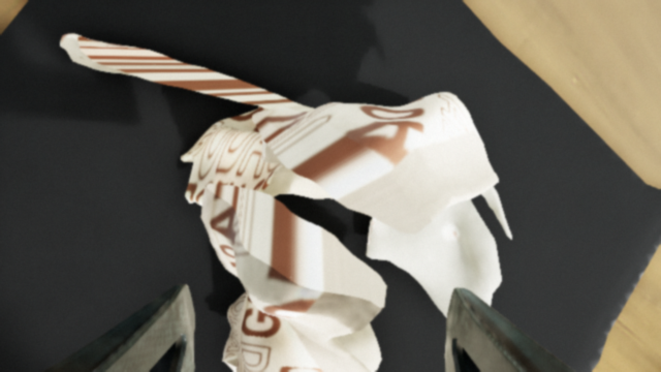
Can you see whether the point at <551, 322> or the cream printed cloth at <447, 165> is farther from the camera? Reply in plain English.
Comparing how far the point at <551, 322> and the cream printed cloth at <447, 165> are from the camera, the farther is the point at <551, 322>.
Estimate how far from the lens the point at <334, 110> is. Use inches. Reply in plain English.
The point at <334, 110> is at a depth of 3.6 in.
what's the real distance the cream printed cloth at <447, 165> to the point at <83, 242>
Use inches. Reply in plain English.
The cream printed cloth at <447, 165> and the point at <83, 242> sit about 5.3 in from each other.
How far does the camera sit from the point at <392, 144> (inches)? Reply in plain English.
Seen from the camera, the point at <392, 144> lies at a depth of 3.4 in.
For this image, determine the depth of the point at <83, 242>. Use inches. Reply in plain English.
Seen from the camera, the point at <83, 242> lies at a depth of 5.6 in.
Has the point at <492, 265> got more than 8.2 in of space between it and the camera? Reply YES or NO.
NO
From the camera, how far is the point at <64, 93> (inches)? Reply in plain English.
From where the picture was taken, the point at <64, 93> is about 5.2 in away.
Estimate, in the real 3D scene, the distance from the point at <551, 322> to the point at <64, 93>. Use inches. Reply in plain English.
The distance from the point at <551, 322> to the point at <64, 93> is 10.2 in.
